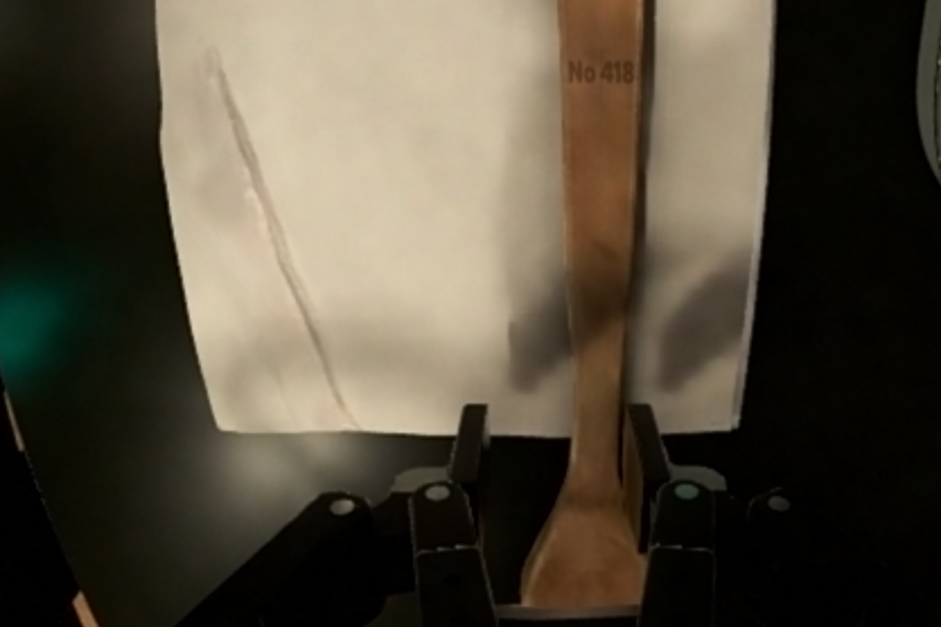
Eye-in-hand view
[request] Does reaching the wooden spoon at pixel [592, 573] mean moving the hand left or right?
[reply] Right
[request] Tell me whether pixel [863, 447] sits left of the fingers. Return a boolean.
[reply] False
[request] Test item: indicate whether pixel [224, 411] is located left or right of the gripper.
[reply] Left
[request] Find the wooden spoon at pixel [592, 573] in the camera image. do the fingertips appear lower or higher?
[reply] Higher
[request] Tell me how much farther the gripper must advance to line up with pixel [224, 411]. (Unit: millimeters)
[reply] 20 mm
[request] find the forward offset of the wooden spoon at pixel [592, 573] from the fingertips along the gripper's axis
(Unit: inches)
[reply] 0.5 in
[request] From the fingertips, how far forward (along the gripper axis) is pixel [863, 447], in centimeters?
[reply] 2.1 cm
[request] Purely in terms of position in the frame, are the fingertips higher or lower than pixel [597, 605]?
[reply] Higher
